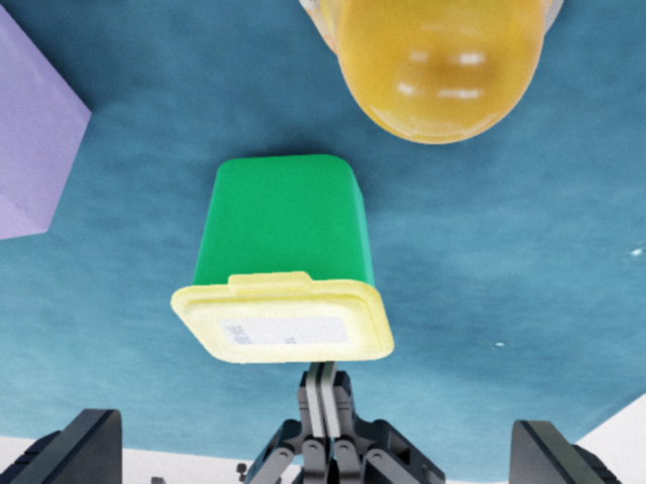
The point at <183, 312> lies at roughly 0.276 m from the camera.
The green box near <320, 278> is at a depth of 0.263 m.
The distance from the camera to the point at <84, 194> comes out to 0.344 m.
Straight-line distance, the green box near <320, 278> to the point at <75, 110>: 0.130 m.
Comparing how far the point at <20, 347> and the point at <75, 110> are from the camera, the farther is the point at <20, 347>.
